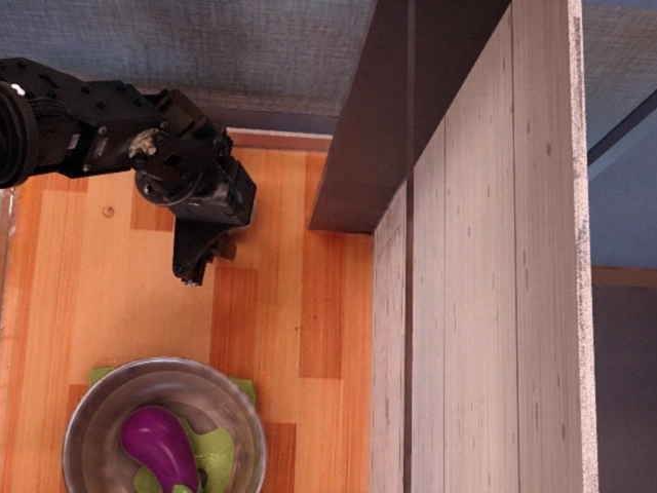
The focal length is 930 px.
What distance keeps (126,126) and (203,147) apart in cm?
6.1

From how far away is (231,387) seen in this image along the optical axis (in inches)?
22.22

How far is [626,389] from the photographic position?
118.1cm

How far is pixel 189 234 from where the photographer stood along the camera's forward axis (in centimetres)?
56.3

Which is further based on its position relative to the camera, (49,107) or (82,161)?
(82,161)

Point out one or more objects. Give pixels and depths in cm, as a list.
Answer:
- purple brinjal (155, 446): 57.5 cm

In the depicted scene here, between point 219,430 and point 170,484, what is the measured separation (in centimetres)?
4.7

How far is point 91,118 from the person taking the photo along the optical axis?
0.425 m

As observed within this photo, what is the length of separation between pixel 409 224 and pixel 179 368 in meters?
0.371

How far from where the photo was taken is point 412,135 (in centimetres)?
24.1

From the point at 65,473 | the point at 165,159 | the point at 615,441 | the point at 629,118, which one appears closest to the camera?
the point at 165,159

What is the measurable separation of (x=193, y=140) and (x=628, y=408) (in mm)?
864

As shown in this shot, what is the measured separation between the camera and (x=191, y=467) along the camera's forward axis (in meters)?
0.582

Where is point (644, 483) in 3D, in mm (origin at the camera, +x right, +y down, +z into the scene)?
(394, 295, 1155)

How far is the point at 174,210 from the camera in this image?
554 mm

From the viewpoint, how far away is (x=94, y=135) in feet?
1.417

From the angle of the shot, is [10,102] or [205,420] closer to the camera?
[10,102]

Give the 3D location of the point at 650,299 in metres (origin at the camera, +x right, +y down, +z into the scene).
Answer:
(0.421, 0.069, 1.212)
